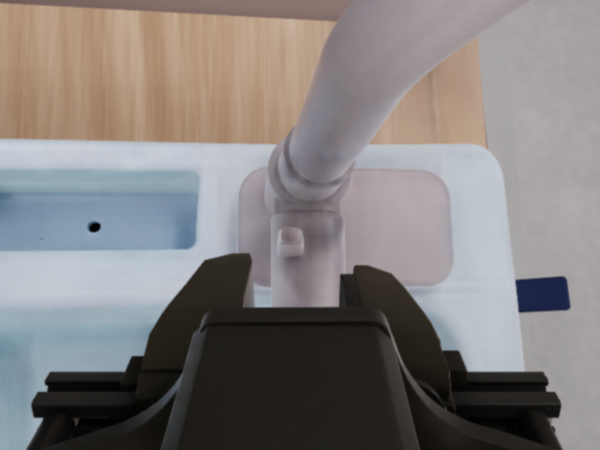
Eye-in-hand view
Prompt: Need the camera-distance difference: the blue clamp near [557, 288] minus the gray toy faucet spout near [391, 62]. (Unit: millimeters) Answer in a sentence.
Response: Along the optical axis, the blue clamp near [557, 288] is offset behind the gray toy faucet spout near [391, 62] by 190 millimetres.

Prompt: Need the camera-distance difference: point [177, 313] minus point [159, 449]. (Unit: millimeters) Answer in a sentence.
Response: Along the optical axis, point [177, 313] is offset behind point [159, 449] by 30 millimetres.

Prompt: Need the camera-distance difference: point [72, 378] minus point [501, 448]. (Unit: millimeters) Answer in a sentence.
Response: Along the optical axis, point [72, 378] is offset behind point [501, 448] by 25 millimetres.

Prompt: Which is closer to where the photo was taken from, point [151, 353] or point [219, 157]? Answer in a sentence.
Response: Of point [151, 353] and point [219, 157], the shallower in depth is point [151, 353].

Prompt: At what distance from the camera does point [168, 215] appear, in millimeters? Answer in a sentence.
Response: Point [168, 215] is at a depth of 275 millimetres.

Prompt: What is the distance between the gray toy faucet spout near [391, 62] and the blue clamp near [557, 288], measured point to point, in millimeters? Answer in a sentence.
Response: The gray toy faucet spout near [391, 62] and the blue clamp near [557, 288] sit about 228 millimetres from each other.

